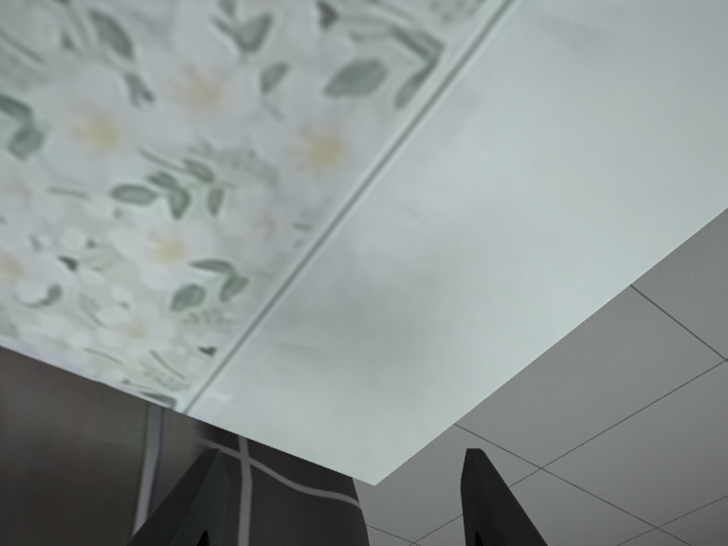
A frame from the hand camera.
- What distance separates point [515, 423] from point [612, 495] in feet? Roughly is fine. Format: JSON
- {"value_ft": 2}
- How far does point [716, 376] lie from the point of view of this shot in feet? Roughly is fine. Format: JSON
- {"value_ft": 4}
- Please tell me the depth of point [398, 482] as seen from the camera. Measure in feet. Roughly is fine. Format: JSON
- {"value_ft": 5}
